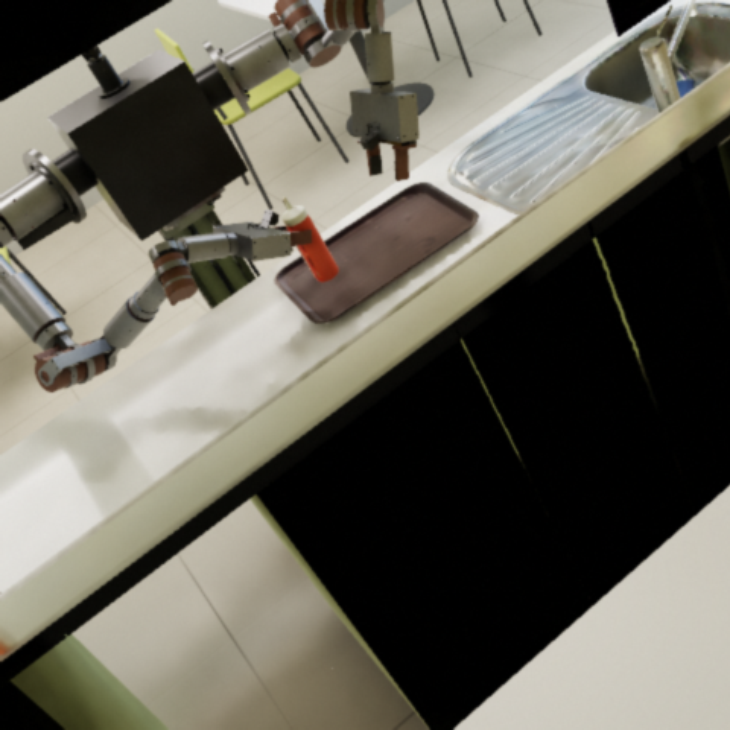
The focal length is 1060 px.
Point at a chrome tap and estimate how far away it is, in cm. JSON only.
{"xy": [653, 63], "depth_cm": 215.7}
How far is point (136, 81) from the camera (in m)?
2.246
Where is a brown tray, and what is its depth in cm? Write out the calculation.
Pixel: (420, 215)
Endpoints: (295, 304), (454, 197)
Size in the image = √((454 - 295)² + (304 - 197)²) = 192 px
Physical size ≈ 41.5 cm
Depth = focal length × physical size / size in the image = 1060 × 41.5 / 192 = 229.1 cm
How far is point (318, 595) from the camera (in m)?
2.885
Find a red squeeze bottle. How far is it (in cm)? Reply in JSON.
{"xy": [321, 269], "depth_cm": 214.7}
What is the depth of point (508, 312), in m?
2.058
